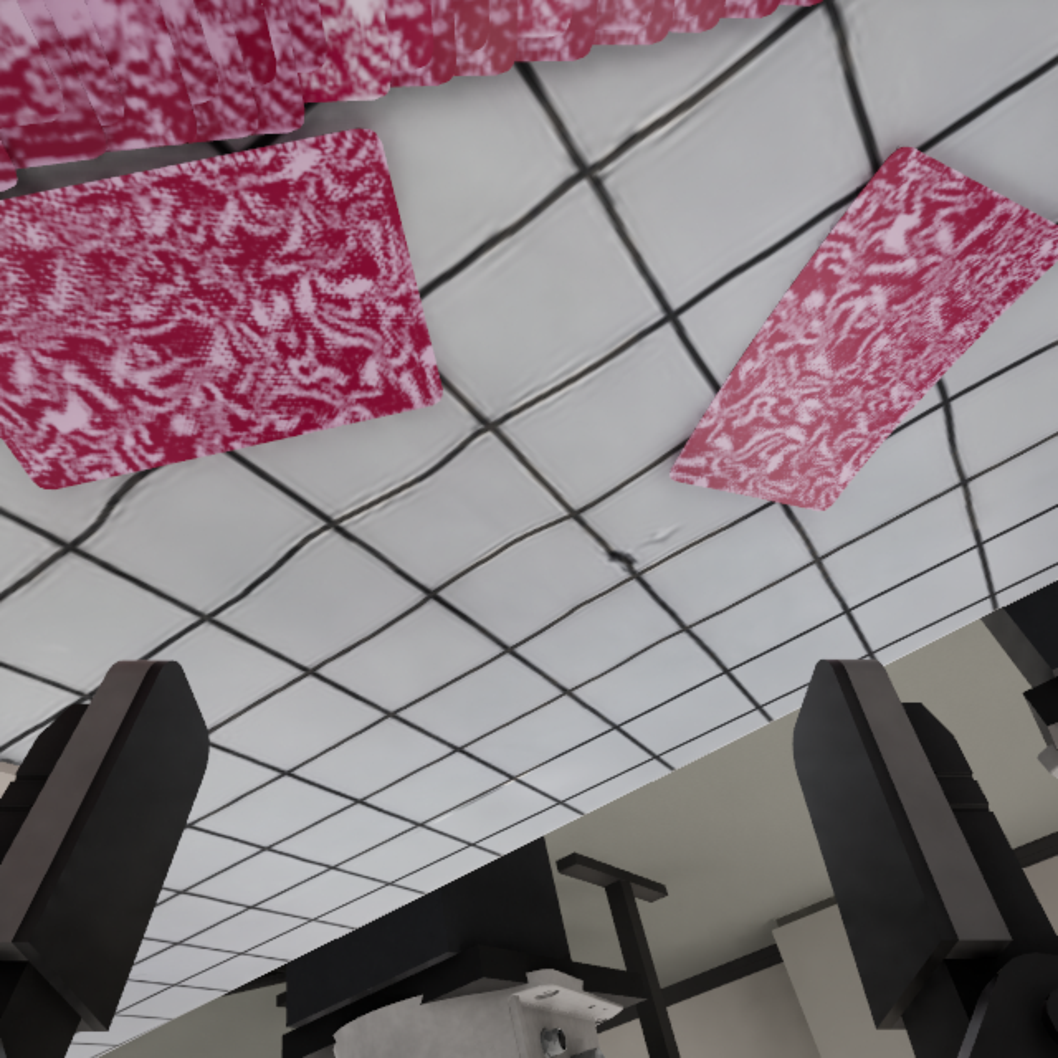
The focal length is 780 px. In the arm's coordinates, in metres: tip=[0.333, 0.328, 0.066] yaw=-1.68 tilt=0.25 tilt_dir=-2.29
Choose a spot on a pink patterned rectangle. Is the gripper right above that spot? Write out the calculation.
Pink patterned rectangle: at (181, 255)
Where the gripper would land: (436, 368)
Gap right in the image ~ -0.043 m
Gap up in the image ~ 0.029 m
Image right, in the arm's axes = (cos(yaw), sin(yaw)) = (cos(-1.68), sin(-1.68)) = (-0.109, -0.994)
Image up, in the arm's axes = (-sin(yaw), cos(yaw)) = (0.994, -0.109)
Move = gap right * image right + gap up * image up = -0.043 * (-0.109, -0.994) + 0.029 * (0.994, -0.109) = (0.034, 0.040) m
New position = tip + move = (0.333, 0.328) + (0.034, 0.040) = (0.367, 0.368) m
Distance to move = sqrt(0.034**2 + 0.040**2) = 0.052 m
Lined up (within 0.02 m)? 0.052 >= 0.02, so no
